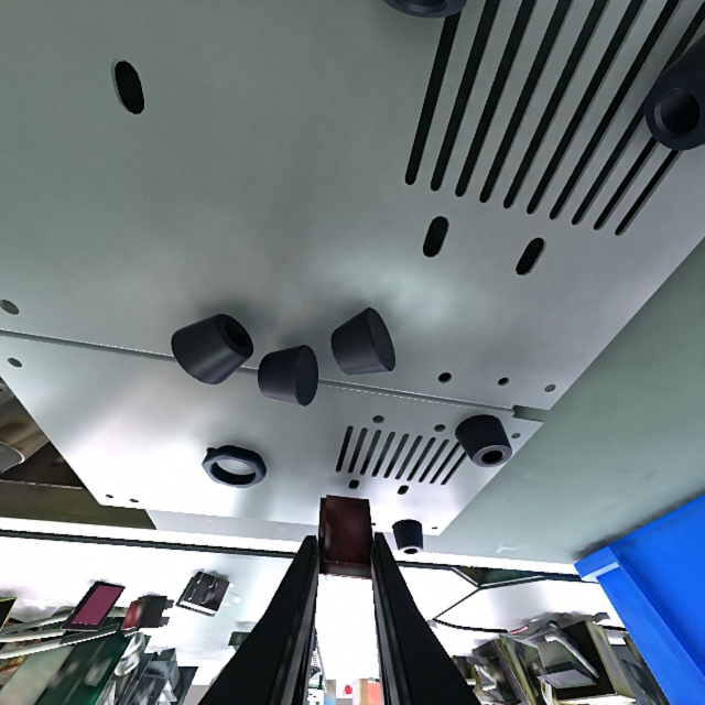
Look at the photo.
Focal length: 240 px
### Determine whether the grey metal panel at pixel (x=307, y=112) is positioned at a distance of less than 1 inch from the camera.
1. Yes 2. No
2

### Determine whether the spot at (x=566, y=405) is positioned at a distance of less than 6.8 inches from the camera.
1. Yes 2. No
1

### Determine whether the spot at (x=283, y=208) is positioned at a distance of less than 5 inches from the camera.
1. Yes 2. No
1

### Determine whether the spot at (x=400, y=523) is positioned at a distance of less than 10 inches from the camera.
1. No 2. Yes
2

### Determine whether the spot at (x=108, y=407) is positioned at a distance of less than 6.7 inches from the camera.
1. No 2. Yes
2

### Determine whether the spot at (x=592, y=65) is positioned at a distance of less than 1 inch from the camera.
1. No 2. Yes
1

